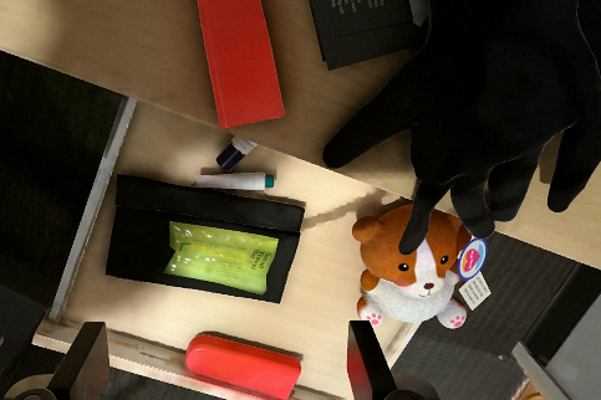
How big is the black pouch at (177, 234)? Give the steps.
Actual size ≈ 16.9 cm
Endpoints: (113, 224), (295, 254)
Size in pixels = √((295 - 113)² + (254 - 224)²) = 184 px
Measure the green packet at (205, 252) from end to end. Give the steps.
Actual size ≈ 9.6 cm
Endpoints: (169, 244), (269, 266)
Size in pixels = √((269 - 169)² + (266 - 244)²) = 102 px
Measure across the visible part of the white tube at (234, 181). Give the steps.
Actual size ≈ 6.1 cm
Endpoints: (196, 181), (266, 181)
Size in pixels = 266 - 196 = 70 px
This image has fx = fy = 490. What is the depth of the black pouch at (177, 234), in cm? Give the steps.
Depth = focal length × actual size / size in pixels = 490 × 16.9 / 184 = 45.0 cm
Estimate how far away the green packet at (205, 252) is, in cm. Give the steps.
Depth = focal length × actual size / size in pixels = 490 × 9.6 / 102 = 46.1 cm
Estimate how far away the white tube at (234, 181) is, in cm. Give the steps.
Depth = focal length × actual size / size in pixels = 490 × 6.1 / 70 = 42.7 cm
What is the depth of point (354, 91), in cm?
32.6
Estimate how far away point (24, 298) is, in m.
1.010
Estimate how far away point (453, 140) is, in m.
0.298
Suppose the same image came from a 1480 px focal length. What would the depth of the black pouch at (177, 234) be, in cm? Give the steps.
Depth = focal length × actual size / size in pixels = 1480 × 16.9 / 184 = 135.9 cm
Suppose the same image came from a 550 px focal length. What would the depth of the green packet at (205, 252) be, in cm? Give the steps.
Depth = focal length × actual size / size in pixels = 550 × 9.6 / 102 = 51.8 cm
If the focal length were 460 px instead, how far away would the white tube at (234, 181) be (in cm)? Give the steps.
Depth = focal length × actual size / size in pixels = 460 × 6.1 / 70 = 40.1 cm
